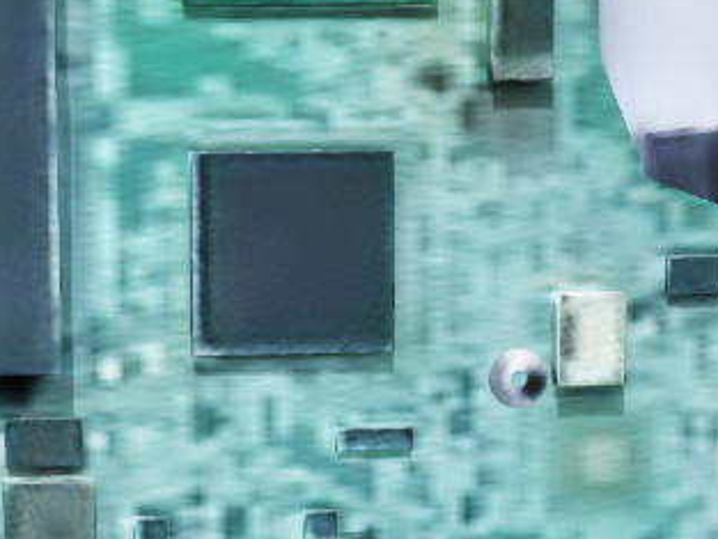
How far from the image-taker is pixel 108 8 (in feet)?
0.59

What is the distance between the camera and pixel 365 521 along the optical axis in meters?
0.19

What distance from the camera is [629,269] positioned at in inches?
7.39

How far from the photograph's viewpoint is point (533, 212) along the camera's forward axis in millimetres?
186

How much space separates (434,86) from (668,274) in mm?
27

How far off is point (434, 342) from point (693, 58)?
3.5 cm

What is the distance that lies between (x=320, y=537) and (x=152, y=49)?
0.149 feet

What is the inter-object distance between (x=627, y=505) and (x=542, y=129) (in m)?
0.04

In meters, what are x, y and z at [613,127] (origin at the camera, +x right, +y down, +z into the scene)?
(0.023, -0.013, 0.187)

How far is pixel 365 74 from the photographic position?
0.18 metres

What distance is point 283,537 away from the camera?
185 mm

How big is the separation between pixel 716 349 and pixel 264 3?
0.169ft

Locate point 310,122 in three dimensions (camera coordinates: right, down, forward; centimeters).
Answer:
(-0.4, -1.3, 18.3)

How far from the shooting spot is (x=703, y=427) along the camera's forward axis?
19.0 centimetres

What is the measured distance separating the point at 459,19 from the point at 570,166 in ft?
0.05

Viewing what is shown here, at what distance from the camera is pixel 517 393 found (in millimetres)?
186

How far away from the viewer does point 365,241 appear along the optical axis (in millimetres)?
183

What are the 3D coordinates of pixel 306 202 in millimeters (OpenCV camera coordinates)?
(-5, -6, 182)
